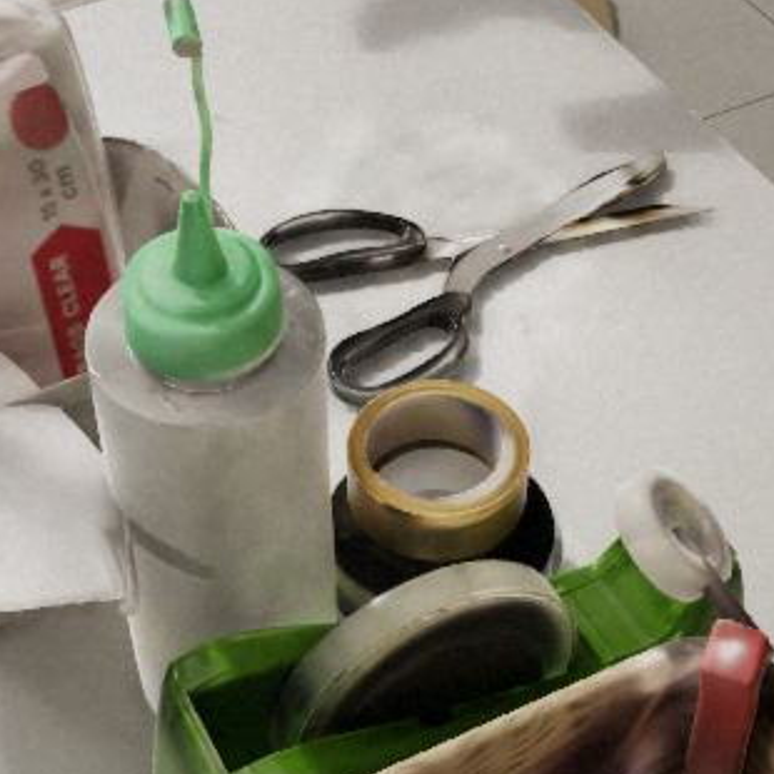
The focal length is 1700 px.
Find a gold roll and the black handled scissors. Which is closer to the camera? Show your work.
Gold roll: pixel (380, 518), depth ~ 59.2 cm
Black handled scissors: pixel (565, 225), depth ~ 77.4 cm
Compare the depths: 59.2 < 77.4
Closer: gold roll
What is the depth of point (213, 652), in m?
0.51
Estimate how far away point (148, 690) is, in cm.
60.1
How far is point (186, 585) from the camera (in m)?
0.53
